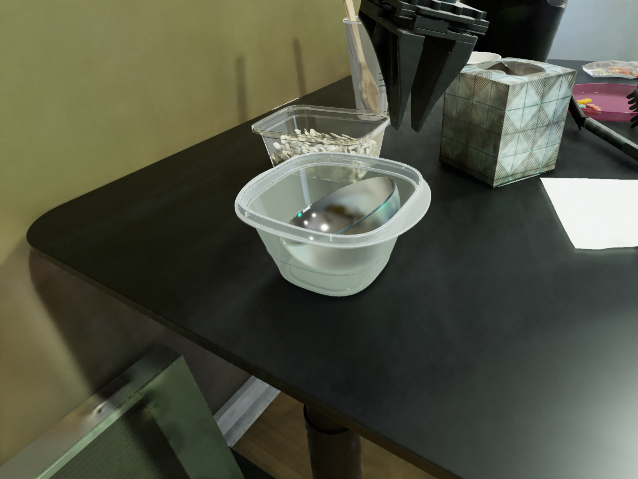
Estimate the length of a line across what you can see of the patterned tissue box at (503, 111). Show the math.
Physical size ≈ 17.9 cm
Edge pixels: (486, 185), (516, 58)
Apparent size = √((516 − 486)² + (185 − 58)²) = 130 px
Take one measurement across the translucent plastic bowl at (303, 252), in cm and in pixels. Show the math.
Physical size ≈ 16.2 cm
Edge pixels: (273, 260), (402, 163)
Apparent size = √((402 − 273)² + (260 − 163)²) = 161 px
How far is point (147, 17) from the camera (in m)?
0.644
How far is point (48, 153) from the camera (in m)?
0.582
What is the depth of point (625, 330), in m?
0.344
